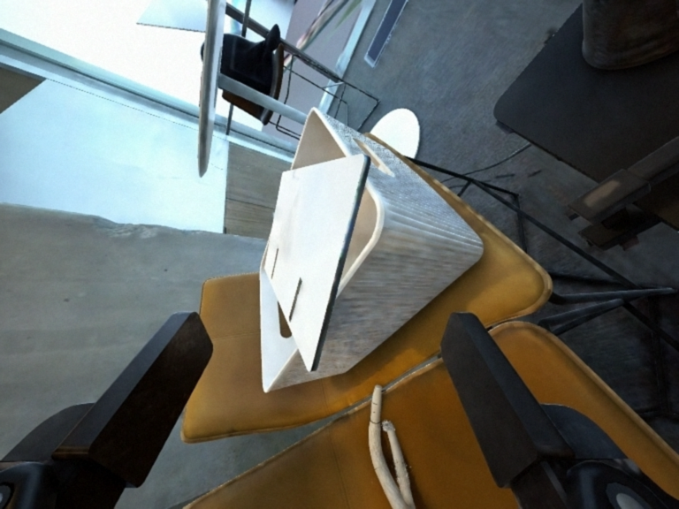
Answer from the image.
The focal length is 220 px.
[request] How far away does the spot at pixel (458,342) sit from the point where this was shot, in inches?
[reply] 2.7 inches.
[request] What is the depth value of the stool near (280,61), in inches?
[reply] 51.3 inches.
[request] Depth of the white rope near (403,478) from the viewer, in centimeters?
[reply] 29.5 centimeters.
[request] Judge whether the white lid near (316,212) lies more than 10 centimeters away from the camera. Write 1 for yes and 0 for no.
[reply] 1
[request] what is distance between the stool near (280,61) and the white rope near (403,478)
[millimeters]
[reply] 1835 millimeters.
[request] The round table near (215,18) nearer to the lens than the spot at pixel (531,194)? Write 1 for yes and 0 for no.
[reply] 1
